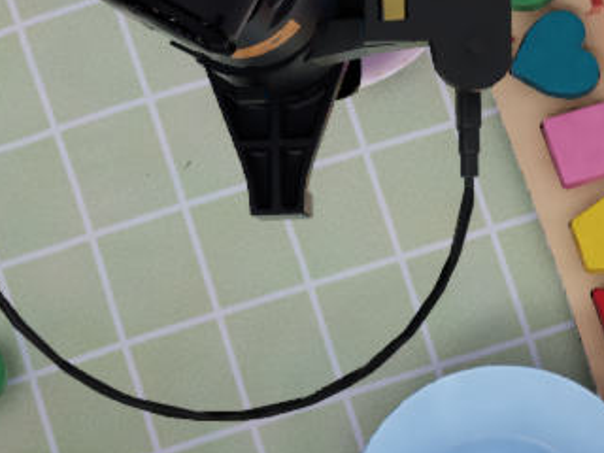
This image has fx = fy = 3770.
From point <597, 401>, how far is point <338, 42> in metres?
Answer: ~0.21 metres
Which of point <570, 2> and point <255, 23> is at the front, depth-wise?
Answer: Point <255, 23>
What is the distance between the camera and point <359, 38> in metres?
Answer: ~1.33 metres
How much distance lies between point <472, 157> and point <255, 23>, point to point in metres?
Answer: ~0.11 metres
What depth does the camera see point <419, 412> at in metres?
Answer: ~1.47 metres
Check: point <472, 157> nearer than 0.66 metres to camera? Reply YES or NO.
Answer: NO
